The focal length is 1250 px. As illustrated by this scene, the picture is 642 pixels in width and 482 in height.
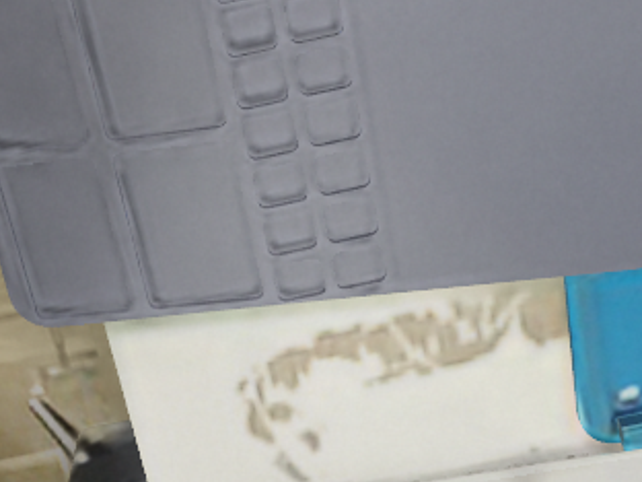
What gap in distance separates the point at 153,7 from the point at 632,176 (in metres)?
0.08

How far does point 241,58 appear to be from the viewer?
0.20 meters

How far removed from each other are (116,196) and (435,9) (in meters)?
0.06

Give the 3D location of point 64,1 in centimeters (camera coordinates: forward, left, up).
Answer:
(19.0, 4.0, 3.7)

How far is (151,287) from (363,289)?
0.04m

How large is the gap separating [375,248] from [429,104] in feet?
0.09

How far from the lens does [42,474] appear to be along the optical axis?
1.22 metres

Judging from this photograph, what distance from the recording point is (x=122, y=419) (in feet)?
3.94

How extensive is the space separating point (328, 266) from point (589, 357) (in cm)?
5.2

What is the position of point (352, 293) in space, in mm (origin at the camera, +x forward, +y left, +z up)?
(215, -5, -9)

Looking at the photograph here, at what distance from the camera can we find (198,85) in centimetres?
19.9

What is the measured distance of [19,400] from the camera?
1.19m

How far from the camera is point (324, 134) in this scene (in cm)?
20.3

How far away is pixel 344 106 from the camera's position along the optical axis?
20.2cm

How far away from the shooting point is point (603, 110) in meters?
0.20

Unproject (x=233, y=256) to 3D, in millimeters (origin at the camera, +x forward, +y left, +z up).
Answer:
(212, 15, -3)

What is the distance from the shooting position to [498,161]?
0.21m
